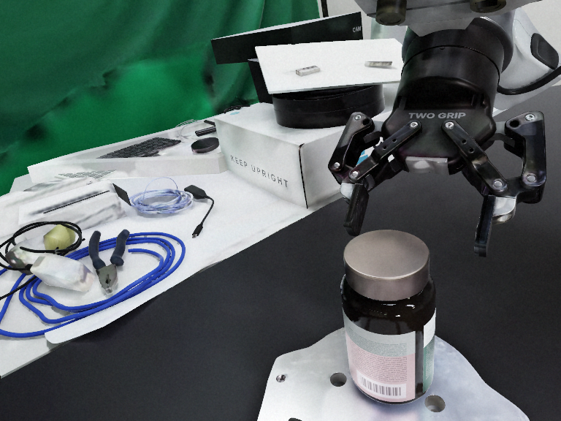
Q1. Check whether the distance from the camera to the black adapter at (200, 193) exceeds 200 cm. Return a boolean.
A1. false

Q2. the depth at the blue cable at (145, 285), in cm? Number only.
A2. 53

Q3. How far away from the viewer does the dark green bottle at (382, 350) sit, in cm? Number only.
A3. 26

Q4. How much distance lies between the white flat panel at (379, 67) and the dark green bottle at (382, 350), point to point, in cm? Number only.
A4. 57

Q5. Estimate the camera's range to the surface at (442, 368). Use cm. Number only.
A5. 31

